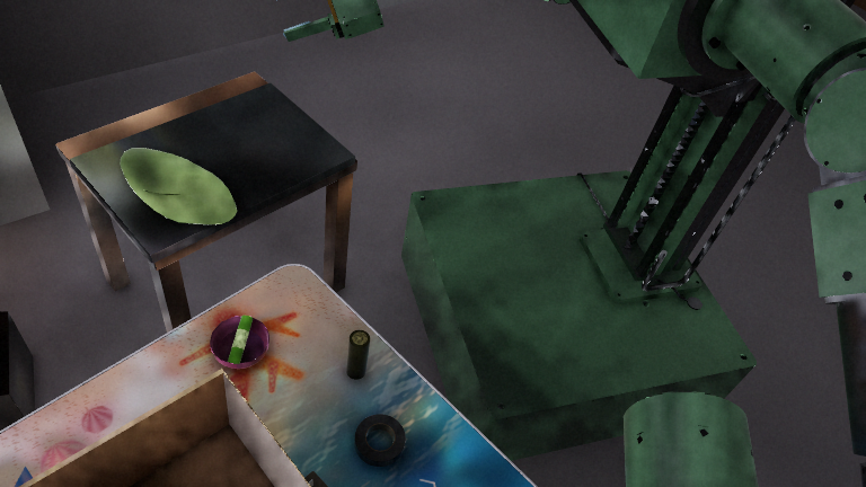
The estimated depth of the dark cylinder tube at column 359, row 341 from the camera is 79.7 centimeters.
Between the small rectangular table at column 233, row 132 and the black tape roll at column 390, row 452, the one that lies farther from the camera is the small rectangular table.
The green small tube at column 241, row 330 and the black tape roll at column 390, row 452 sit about 23.8 centimeters from each other.
